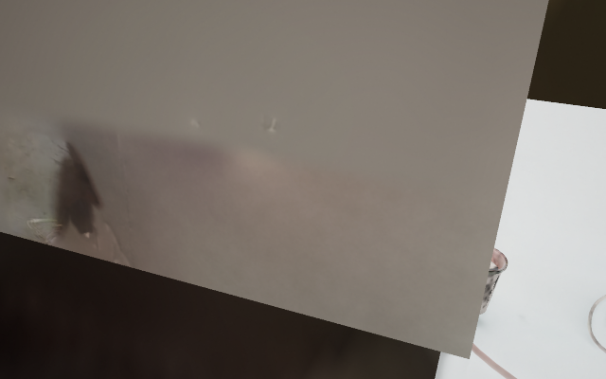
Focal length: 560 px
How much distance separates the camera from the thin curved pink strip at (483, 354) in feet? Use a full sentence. The picture puts the thin curved pink strip at (483, 354) at a depth of 6.4 ft.
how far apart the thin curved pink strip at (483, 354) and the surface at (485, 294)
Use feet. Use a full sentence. The thin curved pink strip at (483, 354) and the surface at (485, 294) are 0.9 ft apart.
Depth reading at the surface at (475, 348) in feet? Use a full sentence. Seen from the camera, the surface at (475, 348) lies at a depth of 6.5 ft.
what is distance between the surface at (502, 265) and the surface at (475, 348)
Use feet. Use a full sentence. The estimated distance from the surface at (475, 348) to the surface at (502, 265) is 1.2 ft.
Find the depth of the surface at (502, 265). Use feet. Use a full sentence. The surface at (502, 265) has a depth from the camera of 7.1 ft.
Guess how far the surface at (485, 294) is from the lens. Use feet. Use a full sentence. The depth of the surface at (485, 294) is 7.0 ft.
